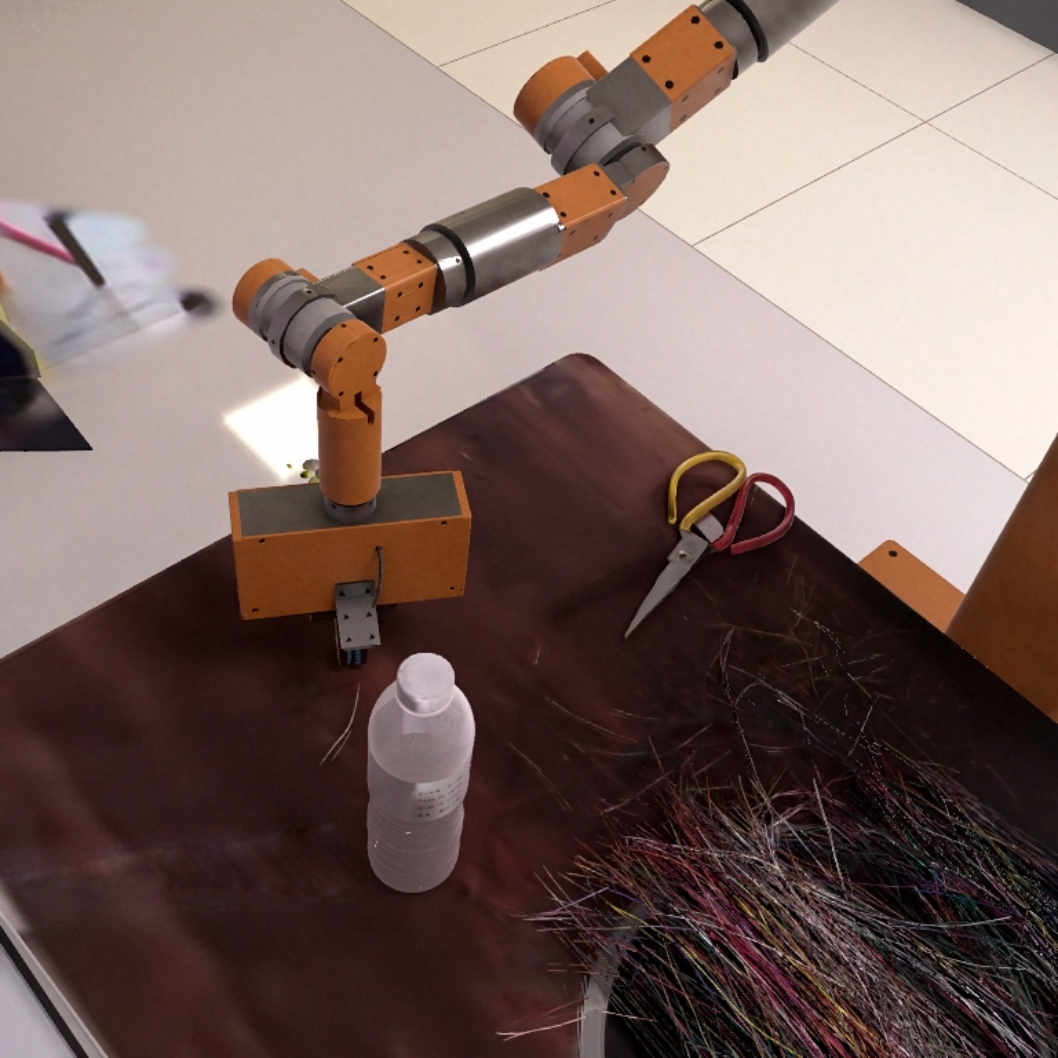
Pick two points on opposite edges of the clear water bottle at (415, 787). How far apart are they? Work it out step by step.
Real size ≈ 6.1 cm
Opposite edges: (367, 784), (466, 791)
Size in the image = √((466 − 367)² + (791 − 784)²) = 99 px
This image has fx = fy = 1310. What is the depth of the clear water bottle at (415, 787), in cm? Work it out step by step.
Depth = focal length × real size ÷ size in the image = 1310 × 6.1 ÷ 99 = 80.7 cm
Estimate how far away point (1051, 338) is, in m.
2.539
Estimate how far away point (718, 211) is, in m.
2.708
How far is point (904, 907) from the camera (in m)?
0.909
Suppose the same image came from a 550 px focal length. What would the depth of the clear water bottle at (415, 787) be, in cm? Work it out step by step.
Depth = focal length × real size ÷ size in the image = 550 × 6.1 ÷ 99 = 33.9 cm
